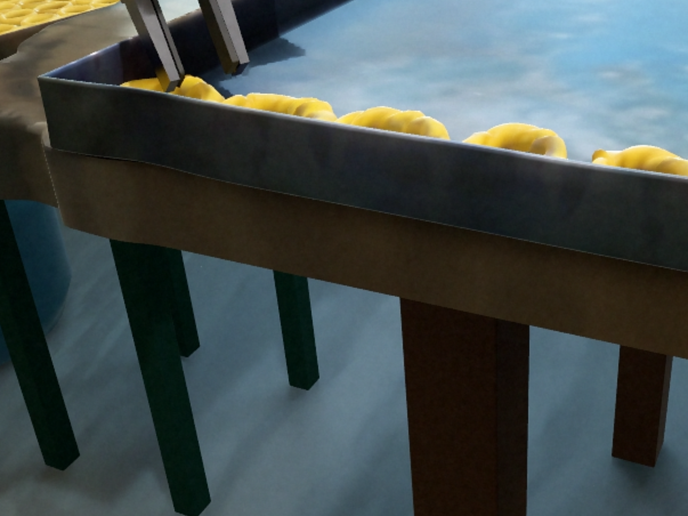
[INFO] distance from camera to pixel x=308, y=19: 20.2 in
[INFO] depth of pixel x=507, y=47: 17.6 in
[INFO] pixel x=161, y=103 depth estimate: 13.5 in
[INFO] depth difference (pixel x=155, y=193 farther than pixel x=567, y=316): 2.7 in
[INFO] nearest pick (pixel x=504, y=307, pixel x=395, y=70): Pixel x=504, y=307
